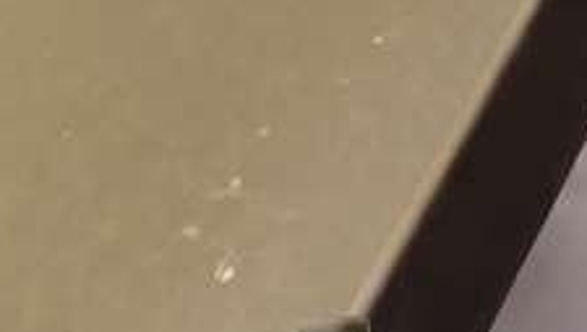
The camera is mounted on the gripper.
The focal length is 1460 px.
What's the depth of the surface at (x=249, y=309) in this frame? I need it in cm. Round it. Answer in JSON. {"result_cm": 23}
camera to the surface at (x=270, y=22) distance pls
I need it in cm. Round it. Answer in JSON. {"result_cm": 27}
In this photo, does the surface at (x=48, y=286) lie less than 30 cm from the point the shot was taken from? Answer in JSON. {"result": true}
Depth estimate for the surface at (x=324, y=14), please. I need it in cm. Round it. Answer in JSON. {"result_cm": 26}
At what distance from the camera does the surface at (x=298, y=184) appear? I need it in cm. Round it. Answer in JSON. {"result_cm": 24}
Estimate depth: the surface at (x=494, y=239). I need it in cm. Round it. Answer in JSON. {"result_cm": 25}
